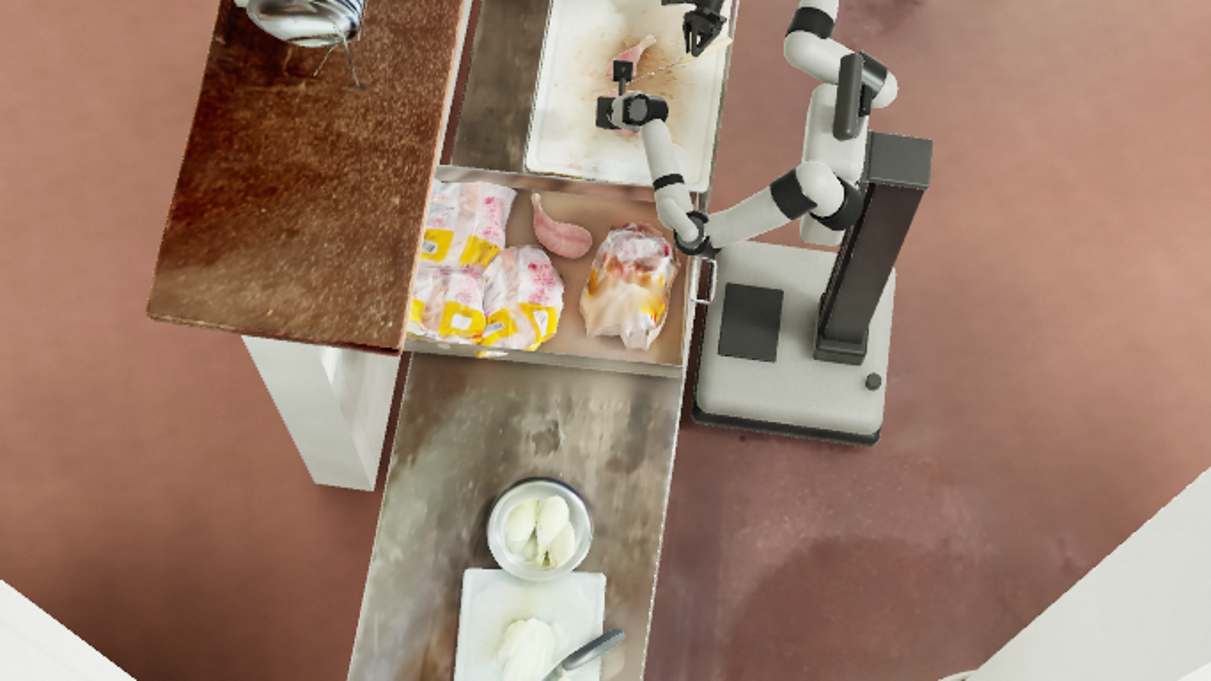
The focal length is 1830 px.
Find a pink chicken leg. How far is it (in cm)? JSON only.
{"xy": [575, 247], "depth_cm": 396.8}
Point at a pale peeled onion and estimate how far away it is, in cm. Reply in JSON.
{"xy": [527, 520], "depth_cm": 373.6}
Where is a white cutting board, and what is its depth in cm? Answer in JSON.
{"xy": [543, 602], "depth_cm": 370.8}
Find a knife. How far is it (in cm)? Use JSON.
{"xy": [617, 635], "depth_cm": 367.1}
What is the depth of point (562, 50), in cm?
415.8
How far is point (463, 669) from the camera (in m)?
3.652
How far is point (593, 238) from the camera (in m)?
4.003
